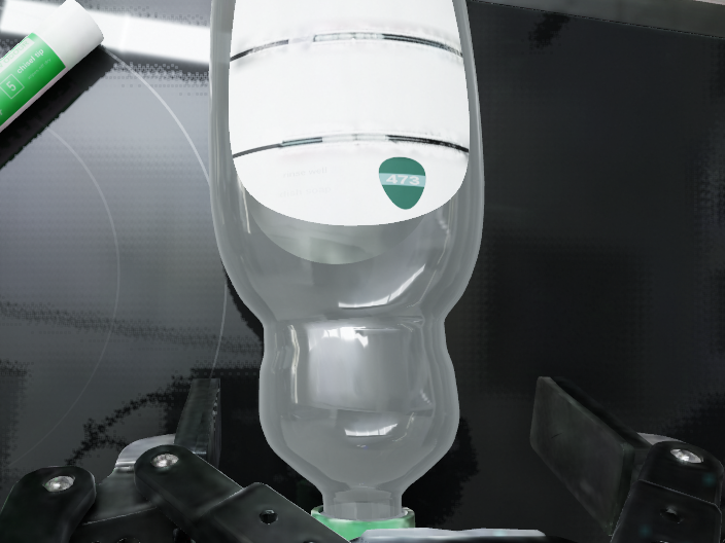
Operator: Between the point at (292, 520) and the clear bottle near (346, 306), which is nearer the lens?
Robot: the point at (292, 520)
Operator: If you measured straight from the point at (159, 89) to the point at (672, 142) with a ruler, what would you get? [centimeters]
Robot: 20.2 cm
Operator: Quick one: depth of the point at (159, 89)? [centimeters]
Robot: 21.1 cm
Operator: How far from the camera would you say the point at (523, 146) is? [centimeters]
Robot: 23.4 cm
Operator: What depth would a depth sensor at the camera report for the point at (562, 175)? [centimeters]
Robot: 23.4 cm
Operator: Estimate depth: the point at (192, 6). [centimeters]
Robot: 22.1 cm
Operator: does the point at (672, 142) sit further than 10 cm away from the lens
Robot: yes
Operator: What's the straight distance from the point at (562, 175) over to the clear bottle near (346, 306)? [centimeters]
Robot: 12.0 cm
